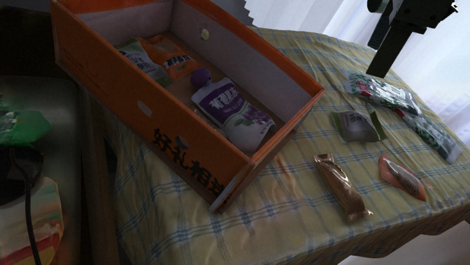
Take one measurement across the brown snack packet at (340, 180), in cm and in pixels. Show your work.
Real span ~ 8.5 cm
Edges: (326, 153), (360, 218)
Span in pixels = sqrt((360 - 326)**2 + (218 - 153)**2) = 73 px
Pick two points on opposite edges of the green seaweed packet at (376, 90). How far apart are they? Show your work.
Real span ~ 14.7 cm
Edges: (344, 79), (417, 105)
Span in pixels = sqrt((417 - 344)**2 + (105 - 79)**2) = 77 px
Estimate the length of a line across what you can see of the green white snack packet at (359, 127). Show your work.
Real span ~ 4.8 cm
Edges: (358, 111), (360, 141)
Span in pixels = sqrt((360 - 358)**2 + (141 - 111)**2) = 30 px
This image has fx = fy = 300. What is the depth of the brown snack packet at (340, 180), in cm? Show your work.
Distance from the camera = focal length * real span / span in pixels = 300 * 8.5 / 73 = 34.9 cm
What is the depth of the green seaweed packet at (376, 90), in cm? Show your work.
Distance from the camera = focal length * real span / span in pixels = 300 * 14.7 / 77 = 57.3 cm
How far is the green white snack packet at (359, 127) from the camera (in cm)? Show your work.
Distance from the camera = focal length * real span / span in pixels = 300 * 4.8 / 30 = 48.0 cm
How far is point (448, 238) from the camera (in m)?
0.662
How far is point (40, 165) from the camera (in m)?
0.405
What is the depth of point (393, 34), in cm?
35.6
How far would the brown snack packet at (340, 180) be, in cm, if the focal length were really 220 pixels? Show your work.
Distance from the camera = focal length * real span / span in pixels = 220 * 8.5 / 73 = 25.6 cm
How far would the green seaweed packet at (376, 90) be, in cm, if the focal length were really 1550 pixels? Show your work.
Distance from the camera = focal length * real span / span in pixels = 1550 * 14.7 / 77 = 295.9 cm
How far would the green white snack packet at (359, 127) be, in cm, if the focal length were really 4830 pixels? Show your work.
Distance from the camera = focal length * real span / span in pixels = 4830 * 4.8 / 30 = 772.8 cm
